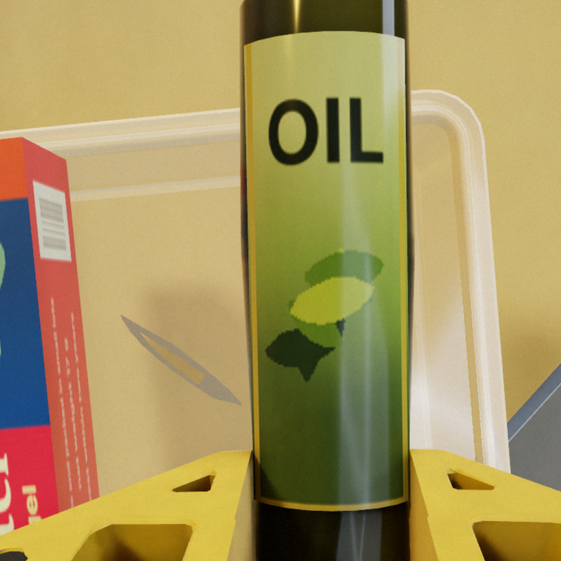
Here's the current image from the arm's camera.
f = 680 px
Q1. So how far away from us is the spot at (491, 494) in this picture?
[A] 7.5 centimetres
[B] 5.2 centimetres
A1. [A] 7.5 centimetres

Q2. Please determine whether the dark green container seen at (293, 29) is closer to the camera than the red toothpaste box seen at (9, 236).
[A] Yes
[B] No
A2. [A] Yes

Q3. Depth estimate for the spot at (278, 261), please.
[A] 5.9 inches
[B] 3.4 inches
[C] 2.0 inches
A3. [B] 3.4 inches

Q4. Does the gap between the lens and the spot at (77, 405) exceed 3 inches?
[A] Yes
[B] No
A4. [A] Yes

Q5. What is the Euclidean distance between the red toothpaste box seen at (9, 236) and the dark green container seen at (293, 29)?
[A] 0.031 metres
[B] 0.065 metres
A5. [B] 0.065 metres

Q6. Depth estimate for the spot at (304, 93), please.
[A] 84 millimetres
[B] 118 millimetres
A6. [A] 84 millimetres

